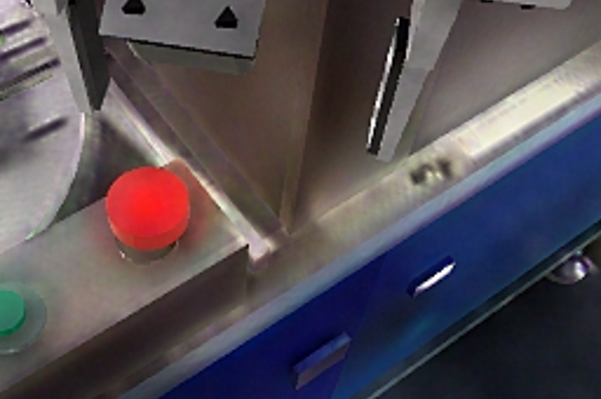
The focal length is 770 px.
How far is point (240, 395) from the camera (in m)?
0.56
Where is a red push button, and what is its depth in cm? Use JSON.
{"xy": [163, 219], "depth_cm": 34.0}
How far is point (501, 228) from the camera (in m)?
0.67
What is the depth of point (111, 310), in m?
0.34
